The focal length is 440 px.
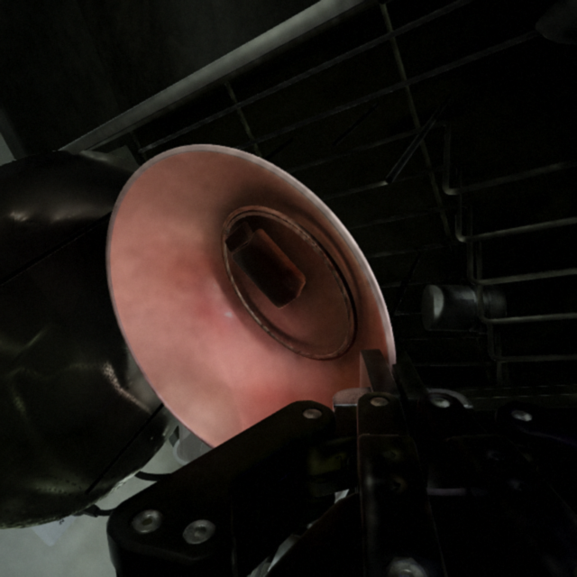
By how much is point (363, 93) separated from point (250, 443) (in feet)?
0.813

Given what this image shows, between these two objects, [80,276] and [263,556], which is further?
[80,276]

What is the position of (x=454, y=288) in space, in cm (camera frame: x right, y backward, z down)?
(9.1, -24.1, 0.0)

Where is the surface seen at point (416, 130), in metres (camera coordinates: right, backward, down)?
(0.065, -0.223, -0.080)

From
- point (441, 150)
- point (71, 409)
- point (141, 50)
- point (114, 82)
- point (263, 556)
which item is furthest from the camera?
point (114, 82)

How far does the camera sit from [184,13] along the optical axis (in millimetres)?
317

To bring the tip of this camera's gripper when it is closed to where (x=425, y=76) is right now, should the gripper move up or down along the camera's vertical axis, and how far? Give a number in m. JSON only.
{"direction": "up", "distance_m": 0.132}

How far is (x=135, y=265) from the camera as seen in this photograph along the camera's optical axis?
223mm

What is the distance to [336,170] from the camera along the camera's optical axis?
0.321 m

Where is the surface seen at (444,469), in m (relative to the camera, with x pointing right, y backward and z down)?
(0.035, -0.100, 0.041)

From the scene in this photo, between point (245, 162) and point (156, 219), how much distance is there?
0.072m

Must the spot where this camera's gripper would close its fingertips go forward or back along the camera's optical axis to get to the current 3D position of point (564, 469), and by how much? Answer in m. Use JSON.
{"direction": "back", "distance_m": 0.057}

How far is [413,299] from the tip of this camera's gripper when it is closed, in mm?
205

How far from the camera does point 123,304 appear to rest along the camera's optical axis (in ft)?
0.749

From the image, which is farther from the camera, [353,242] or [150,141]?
[150,141]

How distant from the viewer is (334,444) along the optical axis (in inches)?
4.34

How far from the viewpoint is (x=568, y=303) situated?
299mm

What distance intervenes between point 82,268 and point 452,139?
0.235 meters

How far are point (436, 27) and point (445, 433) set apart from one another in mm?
232

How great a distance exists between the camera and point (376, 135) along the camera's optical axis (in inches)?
11.53

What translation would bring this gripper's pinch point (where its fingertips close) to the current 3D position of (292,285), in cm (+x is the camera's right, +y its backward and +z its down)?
(-3.3, -2.6, -3.3)

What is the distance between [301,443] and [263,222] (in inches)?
4.75

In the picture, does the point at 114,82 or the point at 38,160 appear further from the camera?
the point at 114,82

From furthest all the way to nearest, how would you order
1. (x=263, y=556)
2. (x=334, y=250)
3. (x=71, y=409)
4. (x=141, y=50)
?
(x=141, y=50) > (x=71, y=409) > (x=334, y=250) > (x=263, y=556)

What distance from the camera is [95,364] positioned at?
0.267 m

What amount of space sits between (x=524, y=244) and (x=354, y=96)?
5.81 inches

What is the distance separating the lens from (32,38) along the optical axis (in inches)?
12.79
